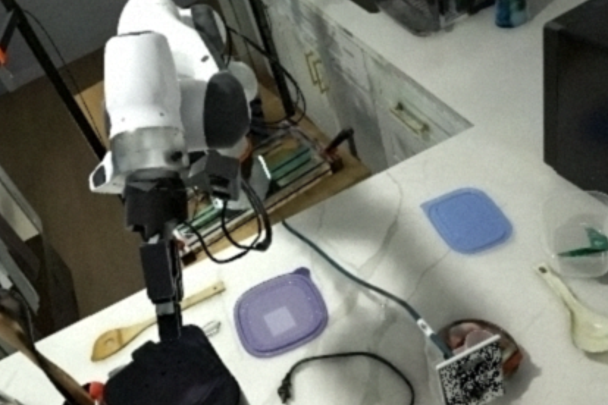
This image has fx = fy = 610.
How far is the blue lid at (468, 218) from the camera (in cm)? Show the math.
Actual size ≈ 12.4 cm
Opposite edges: (440, 237), (493, 202)
Size in pixels = sqrt((493 - 440)^2 + (237 - 202)^2) = 64 px
Distance = focal length * actual size / size in pixels = 610 * 12.4 / 64 = 118.2 cm
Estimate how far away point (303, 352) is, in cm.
107.9
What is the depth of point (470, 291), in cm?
105.8
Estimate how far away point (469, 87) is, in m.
1.457
